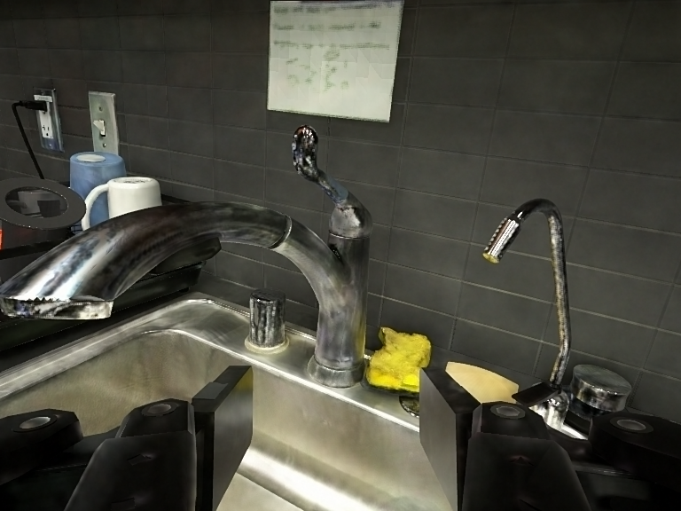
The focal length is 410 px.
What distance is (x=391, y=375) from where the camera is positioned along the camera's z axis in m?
0.422

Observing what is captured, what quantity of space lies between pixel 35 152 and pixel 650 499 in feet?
3.425

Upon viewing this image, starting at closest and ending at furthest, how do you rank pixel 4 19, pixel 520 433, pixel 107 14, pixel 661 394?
pixel 520 433 < pixel 661 394 < pixel 107 14 < pixel 4 19

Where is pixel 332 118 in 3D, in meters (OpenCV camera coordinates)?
(-0.009, -0.171, 0.516)

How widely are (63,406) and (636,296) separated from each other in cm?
59.7

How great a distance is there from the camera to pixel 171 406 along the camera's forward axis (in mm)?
75

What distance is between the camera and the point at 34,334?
1.450 feet

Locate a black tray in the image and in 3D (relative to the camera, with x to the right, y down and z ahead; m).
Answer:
[128, 296], at (-0.268, 0.052, 0.522)

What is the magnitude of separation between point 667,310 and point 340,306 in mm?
319

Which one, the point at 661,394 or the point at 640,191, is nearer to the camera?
the point at 640,191

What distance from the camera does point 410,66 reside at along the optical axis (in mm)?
458

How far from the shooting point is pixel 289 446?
0.473 metres

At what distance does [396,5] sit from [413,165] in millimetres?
170

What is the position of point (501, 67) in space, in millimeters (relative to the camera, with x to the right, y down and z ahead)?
(162, -189, 418)

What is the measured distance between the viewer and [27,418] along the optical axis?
0.071 m

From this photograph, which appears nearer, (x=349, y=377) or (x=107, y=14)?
(x=349, y=377)

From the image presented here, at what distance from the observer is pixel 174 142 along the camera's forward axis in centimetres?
65.0

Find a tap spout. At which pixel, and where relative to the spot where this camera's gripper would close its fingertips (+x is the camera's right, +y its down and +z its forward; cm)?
[101, 248], offset (-12.6, -4.5, 9.8)

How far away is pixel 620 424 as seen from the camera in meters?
0.069
